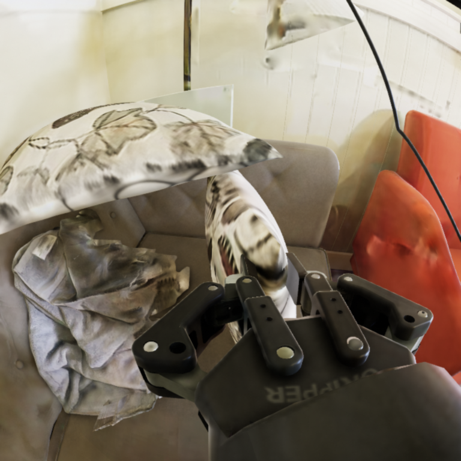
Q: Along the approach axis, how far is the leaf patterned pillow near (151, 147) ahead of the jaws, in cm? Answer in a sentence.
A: Ignoring sideways offset, the leaf patterned pillow near (151, 147) is ahead of the fingertips along the approach axis by 10.3 centimetres.
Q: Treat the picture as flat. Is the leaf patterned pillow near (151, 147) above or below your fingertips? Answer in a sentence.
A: In the picture, the leaf patterned pillow near (151, 147) is above the fingertips.
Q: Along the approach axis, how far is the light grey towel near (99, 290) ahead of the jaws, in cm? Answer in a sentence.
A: Ignoring sideways offset, the light grey towel near (99, 290) is ahead of the fingertips along the approach axis by 15.6 centimetres.
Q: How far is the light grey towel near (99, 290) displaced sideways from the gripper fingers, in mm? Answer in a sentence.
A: Taken left-right from the claw, the light grey towel near (99, 290) is located 242 millimetres to the left.
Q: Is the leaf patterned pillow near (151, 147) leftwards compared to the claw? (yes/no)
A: yes
